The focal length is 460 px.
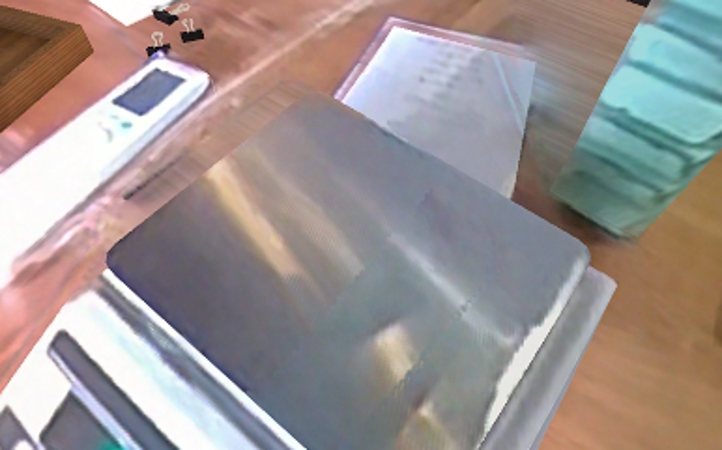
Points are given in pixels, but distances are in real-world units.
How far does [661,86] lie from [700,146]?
3.8 cm

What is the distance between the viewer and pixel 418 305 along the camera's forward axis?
0.654 feet

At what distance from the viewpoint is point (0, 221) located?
0.272m

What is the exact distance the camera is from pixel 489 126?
34.9cm

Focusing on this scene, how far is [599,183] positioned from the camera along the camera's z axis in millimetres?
286

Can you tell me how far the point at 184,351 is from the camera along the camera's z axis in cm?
19.3

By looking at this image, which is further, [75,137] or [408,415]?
[75,137]

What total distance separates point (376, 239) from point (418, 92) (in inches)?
7.62

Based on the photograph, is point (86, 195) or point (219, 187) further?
point (86, 195)

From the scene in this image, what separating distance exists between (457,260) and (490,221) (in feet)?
0.097

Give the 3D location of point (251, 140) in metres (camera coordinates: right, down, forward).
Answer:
(-0.060, -0.047, 0.252)

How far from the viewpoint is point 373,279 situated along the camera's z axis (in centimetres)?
20.6

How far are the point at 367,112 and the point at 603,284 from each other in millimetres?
208

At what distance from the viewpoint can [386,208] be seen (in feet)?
0.750

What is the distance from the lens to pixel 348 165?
244mm

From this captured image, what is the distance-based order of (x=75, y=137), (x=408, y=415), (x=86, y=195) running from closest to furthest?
(x=408, y=415) < (x=86, y=195) < (x=75, y=137)

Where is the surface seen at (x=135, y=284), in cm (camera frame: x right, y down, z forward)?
(-9.8, 2.6, 20.1)
